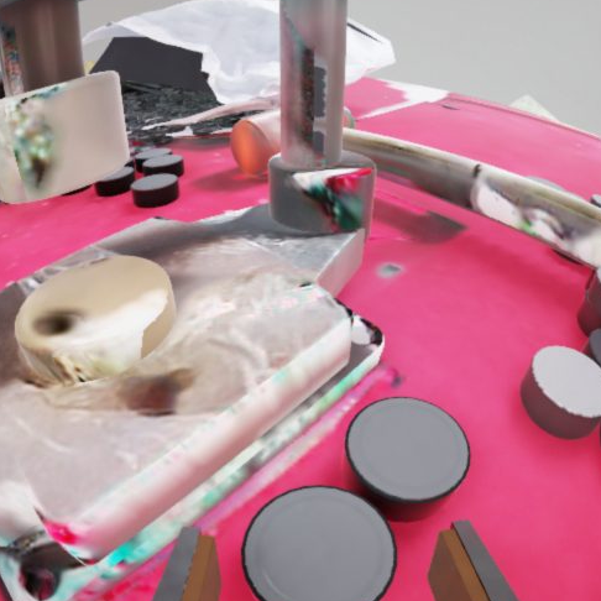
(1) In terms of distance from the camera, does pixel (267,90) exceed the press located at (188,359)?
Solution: yep
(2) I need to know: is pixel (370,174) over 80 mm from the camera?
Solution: yep
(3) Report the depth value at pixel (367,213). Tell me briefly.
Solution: Depth: 167 mm.
